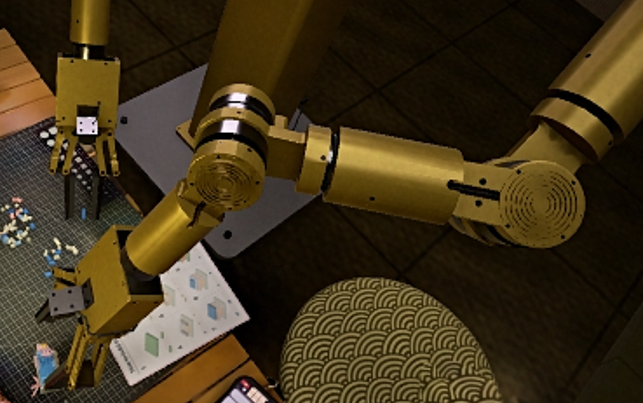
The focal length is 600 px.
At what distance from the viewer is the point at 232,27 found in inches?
41.83

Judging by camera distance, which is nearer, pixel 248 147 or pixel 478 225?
pixel 248 147

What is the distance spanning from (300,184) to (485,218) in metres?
0.159

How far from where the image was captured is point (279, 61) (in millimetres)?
1037

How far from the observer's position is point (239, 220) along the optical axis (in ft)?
4.161

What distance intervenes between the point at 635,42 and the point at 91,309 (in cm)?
56.6

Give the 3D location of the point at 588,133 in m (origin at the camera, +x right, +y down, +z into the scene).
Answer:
(0.234, -0.061, 0.575)

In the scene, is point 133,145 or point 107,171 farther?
point 133,145

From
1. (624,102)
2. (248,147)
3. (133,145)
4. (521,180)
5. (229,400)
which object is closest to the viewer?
(248,147)

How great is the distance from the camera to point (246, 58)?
1.080 metres

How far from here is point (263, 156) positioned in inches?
19.38

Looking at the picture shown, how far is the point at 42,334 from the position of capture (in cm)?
75.5

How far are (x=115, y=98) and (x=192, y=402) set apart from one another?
42.9cm

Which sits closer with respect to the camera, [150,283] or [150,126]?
[150,283]

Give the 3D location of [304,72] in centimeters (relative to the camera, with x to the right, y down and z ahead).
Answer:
(-3.5, -24.6, 114.5)

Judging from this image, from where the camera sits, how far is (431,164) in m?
0.505

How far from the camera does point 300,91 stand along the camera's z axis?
1212mm

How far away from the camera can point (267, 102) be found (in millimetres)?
533

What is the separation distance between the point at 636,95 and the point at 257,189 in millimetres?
352

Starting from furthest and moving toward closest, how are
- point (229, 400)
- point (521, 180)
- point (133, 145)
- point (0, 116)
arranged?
1. point (133, 145)
2. point (0, 116)
3. point (229, 400)
4. point (521, 180)

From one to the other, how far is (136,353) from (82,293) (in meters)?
0.227

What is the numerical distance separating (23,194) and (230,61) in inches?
18.08

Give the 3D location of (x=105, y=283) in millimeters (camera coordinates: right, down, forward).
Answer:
(-211, 81, 565)
